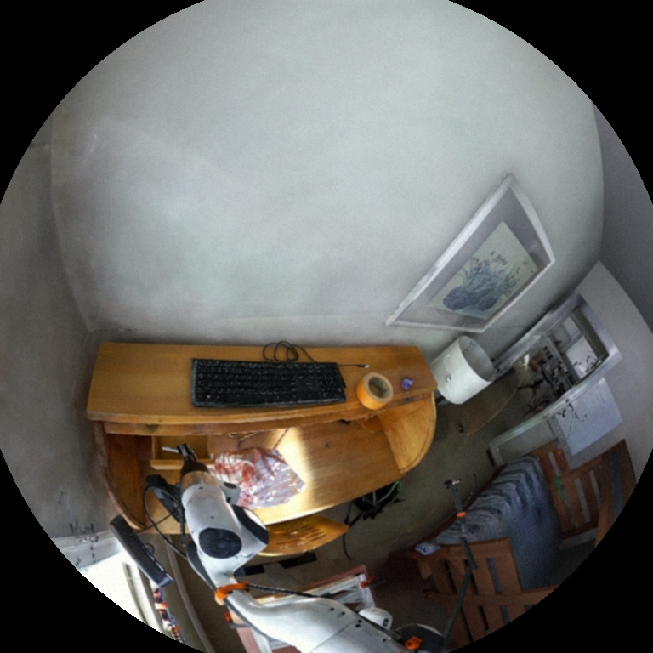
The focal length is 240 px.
A string stretched from point (292, 491) to the black keyboard @ (313, 388) would measure 0.509 m.
A string stretched from point (258, 503) to point (269, 491) would measure 0.078 m.
A string stretched from point (366, 376) to point (285, 494) would measure 0.589 m.
A string stretched from point (207, 547) to point (167, 452) would measure 0.506 m.
